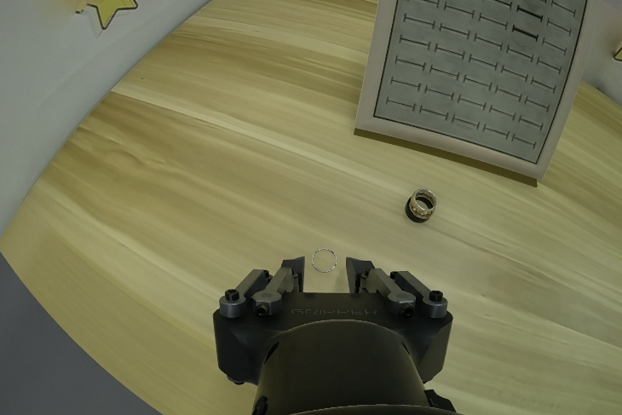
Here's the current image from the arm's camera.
Check which is nearer my gripper tips — the point at [70, 16] or the point at [503, 170].

point at [503, 170]

